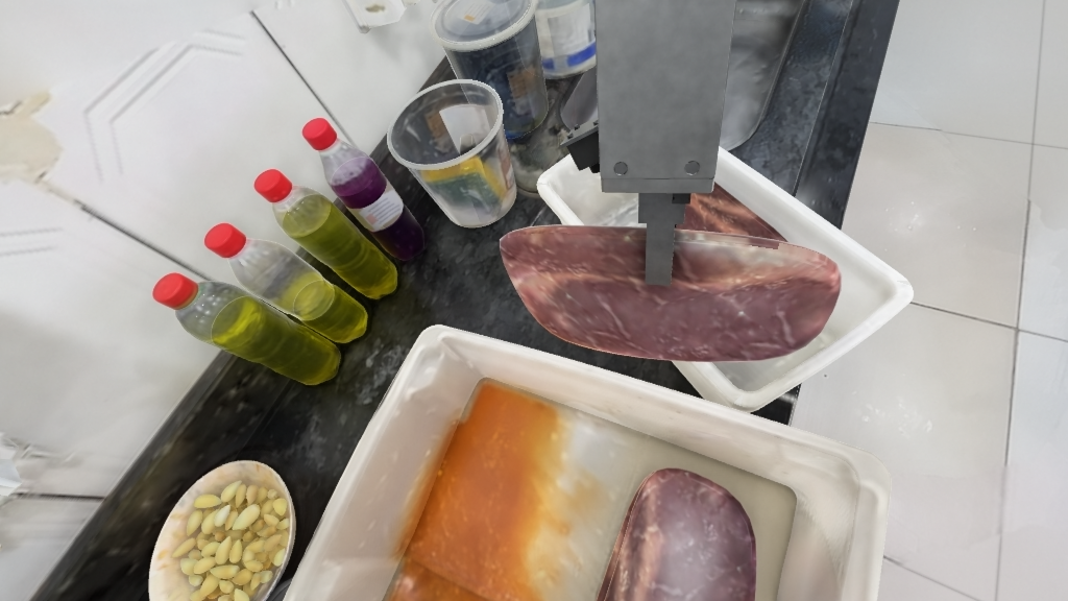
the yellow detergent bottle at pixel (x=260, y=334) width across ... 6 centimetres.
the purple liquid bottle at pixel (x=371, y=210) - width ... 6 centimetres.
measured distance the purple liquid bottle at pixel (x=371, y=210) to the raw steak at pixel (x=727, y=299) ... 43 centimetres.
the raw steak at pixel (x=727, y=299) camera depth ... 27 centimetres.
